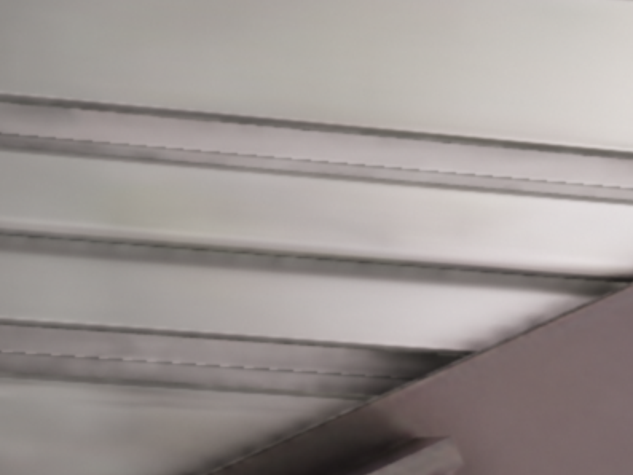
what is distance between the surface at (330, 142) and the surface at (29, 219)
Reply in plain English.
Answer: Roughly 61 mm in a straight line.
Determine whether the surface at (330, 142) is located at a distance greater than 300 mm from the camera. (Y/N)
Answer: Y.
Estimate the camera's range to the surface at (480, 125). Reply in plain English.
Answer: Maybe 354 mm.
